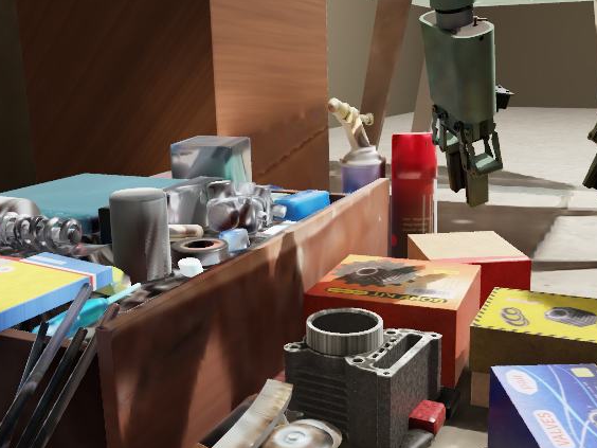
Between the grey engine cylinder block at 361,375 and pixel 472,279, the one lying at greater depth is pixel 472,279.
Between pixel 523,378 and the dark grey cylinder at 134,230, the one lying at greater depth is the dark grey cylinder at 134,230.
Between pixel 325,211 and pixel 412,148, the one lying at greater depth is pixel 412,148.
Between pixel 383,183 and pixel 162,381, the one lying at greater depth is pixel 383,183.
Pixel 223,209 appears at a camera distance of 925 millimetres.
